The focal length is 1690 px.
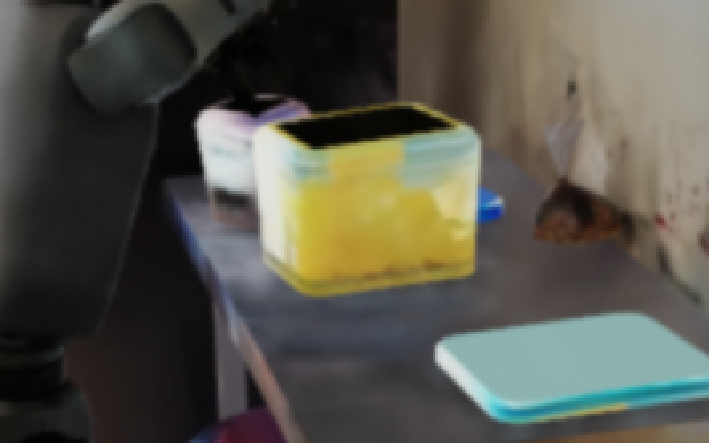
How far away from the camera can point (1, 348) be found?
150.1cm

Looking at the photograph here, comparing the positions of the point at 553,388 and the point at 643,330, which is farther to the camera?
the point at 643,330

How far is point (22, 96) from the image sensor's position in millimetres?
1388

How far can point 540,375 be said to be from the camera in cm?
137.5

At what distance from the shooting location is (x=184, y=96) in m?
1.99

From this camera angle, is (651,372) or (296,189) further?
(296,189)

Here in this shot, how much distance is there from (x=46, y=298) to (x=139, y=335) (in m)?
0.64

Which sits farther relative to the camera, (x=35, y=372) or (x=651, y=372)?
(x=35, y=372)

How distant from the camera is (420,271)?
1.63m

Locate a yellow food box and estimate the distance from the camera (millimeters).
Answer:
(418, 176), 1593 millimeters

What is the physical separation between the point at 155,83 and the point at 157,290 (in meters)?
0.75

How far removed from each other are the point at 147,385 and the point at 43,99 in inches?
30.68

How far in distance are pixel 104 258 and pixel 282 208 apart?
0.23m

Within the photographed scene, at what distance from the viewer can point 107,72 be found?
4.431 feet

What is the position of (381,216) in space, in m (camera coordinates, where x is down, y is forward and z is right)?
(-0.005, 1.592, 0.024)

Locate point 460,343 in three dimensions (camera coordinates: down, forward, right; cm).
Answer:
(10.3, 144.1, 8.9)

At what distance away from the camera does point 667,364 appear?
54.78 inches

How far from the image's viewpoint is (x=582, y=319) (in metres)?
1.49
